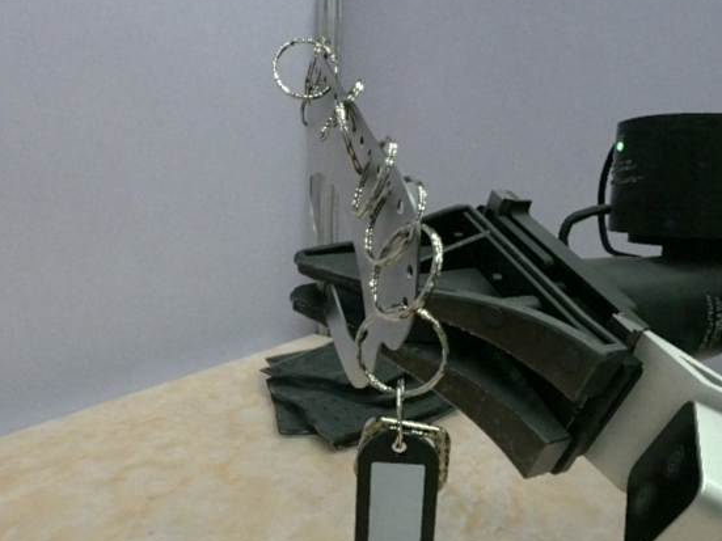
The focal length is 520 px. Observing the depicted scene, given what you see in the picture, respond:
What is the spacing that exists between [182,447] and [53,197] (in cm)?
30.5

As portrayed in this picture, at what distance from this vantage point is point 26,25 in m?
0.549

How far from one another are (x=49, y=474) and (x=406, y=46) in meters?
0.731

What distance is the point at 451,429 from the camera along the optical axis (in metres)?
0.549

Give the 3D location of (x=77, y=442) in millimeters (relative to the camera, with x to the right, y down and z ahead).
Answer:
(-272, 167, 510)

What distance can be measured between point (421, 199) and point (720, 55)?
0.667m

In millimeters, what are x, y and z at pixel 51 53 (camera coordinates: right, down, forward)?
(-317, -223, 569)

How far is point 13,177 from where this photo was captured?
55.2cm

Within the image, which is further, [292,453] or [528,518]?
[292,453]

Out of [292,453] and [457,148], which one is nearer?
[292,453]

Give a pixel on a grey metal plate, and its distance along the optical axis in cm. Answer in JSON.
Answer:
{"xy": [328, 102], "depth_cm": 20.0}

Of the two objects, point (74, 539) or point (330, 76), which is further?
point (74, 539)

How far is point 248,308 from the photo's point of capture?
0.832m

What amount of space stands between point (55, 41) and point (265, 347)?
0.501m

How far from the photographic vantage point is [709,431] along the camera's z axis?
13.5cm

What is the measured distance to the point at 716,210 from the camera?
0.216 metres

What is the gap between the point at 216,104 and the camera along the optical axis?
74.2 centimetres

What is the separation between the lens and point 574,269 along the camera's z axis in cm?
18.8
